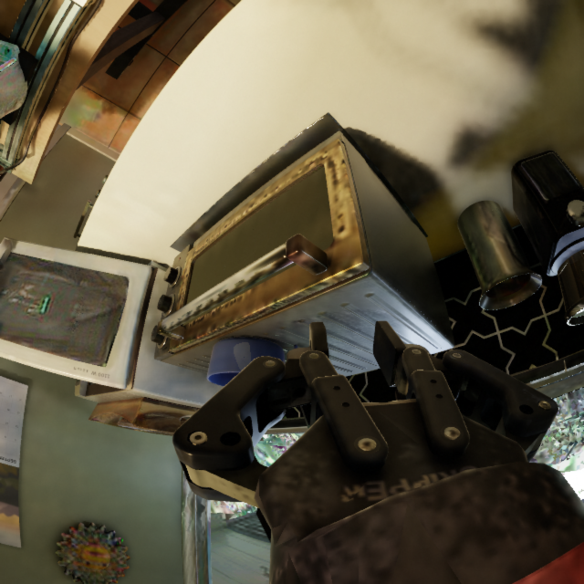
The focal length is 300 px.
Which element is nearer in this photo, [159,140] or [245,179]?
[159,140]

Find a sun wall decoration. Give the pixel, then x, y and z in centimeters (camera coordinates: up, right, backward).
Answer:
[78,553], at (-91.1, -74.5, -54.9)

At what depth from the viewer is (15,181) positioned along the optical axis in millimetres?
849

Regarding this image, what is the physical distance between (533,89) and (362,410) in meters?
0.51

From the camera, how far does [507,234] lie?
1.402ft

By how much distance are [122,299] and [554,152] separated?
0.89m

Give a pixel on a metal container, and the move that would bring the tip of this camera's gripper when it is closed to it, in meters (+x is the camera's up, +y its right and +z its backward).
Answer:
(504, 248), offset (0.100, 0.332, -0.248)

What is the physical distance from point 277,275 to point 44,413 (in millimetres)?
1055

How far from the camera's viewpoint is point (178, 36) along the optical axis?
83.1 centimetres

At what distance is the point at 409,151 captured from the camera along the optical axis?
0.40 m

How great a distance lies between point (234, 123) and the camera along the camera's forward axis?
36.9 centimetres

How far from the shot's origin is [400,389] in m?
0.13

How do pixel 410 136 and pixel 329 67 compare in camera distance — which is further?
pixel 410 136

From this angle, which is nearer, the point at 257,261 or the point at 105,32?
the point at 257,261

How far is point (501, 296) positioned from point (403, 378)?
499mm

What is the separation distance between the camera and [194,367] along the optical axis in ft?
1.66

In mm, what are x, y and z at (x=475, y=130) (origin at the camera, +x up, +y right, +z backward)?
(250, 285, -353)

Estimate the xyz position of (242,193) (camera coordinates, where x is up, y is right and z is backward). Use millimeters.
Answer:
(168, -85, -486)

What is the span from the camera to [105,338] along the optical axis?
50.9 cm
